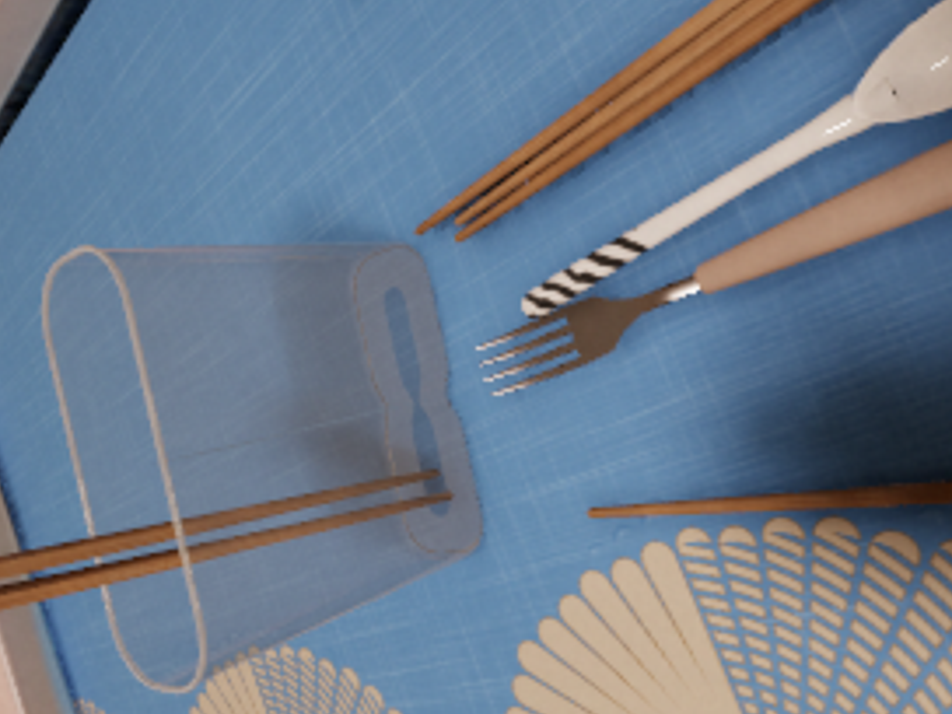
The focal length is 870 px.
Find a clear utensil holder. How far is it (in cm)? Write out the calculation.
Position in the image: (337, 365)
Opposite edges: (222, 245), (310, 629)
Size in the image = √((310 - 222)² + (629 - 245)²) = 394 px
Physical size ≈ 13.3 cm
Depth = focal length × physical size / size in the image = 870 × 13.3 / 394 = 29.4 cm
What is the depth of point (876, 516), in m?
0.26
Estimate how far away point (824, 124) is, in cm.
24.2
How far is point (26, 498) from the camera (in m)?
0.69
